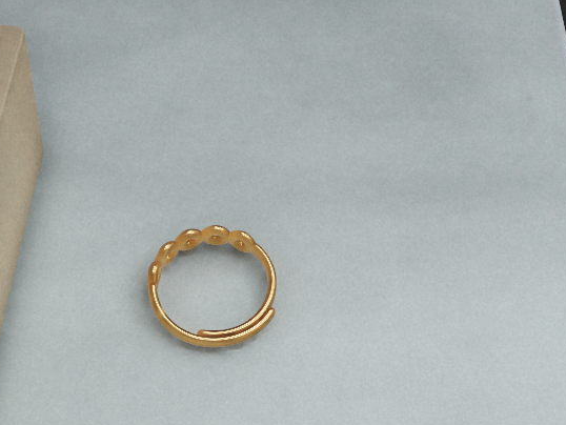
depth of pixel (120, 262)
Give it in inches. Answer in JSON.

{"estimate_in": 7.6}

depth from camera for pixel (280, 81)
Give it in inches. Answer in JSON.

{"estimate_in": 8.7}

Which is farther from the spot the photo was taken from, pixel (269, 23) or pixel (181, 342)? Answer in JSON.

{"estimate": "pixel (269, 23)"}

What is the distance between the camera and pixel (274, 83) in inches? Answer in JSON.

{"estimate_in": 8.7}

Determine whether pixel (448, 155) or pixel (324, 368) is closer to the camera. Answer in JSON.

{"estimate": "pixel (324, 368)"}

Calculate the distance from pixel (269, 23) to pixel (120, 262). Give it in inches. Answer in JSON.

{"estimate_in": 2.6}

How much is the distance from pixel (181, 342) to pixel (324, 368) in inches? Answer in JSON.

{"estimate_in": 0.9}

